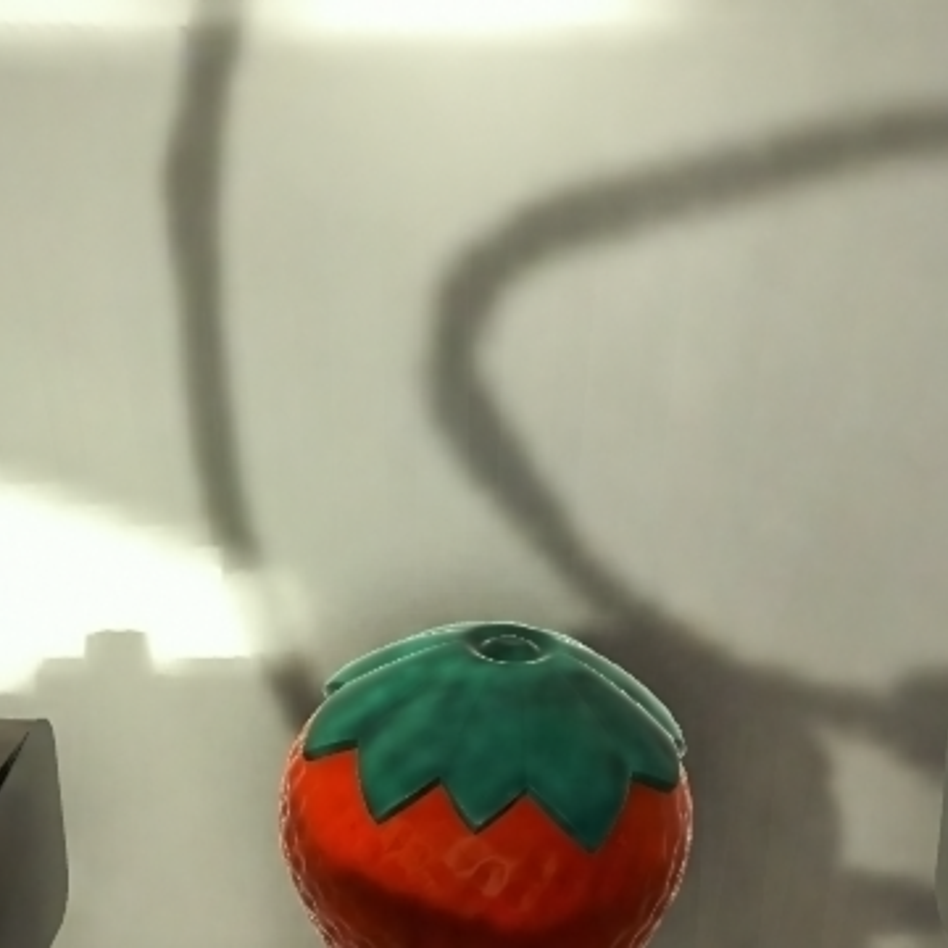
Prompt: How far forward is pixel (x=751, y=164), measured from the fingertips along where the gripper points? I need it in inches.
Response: About 1.0in

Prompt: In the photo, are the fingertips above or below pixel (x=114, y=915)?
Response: Above

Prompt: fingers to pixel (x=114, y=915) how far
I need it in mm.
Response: About 66mm

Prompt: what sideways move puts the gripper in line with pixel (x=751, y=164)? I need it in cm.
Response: Right 2.9cm

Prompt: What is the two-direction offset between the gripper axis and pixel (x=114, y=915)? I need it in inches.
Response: Left 2.0in; down 1.4in

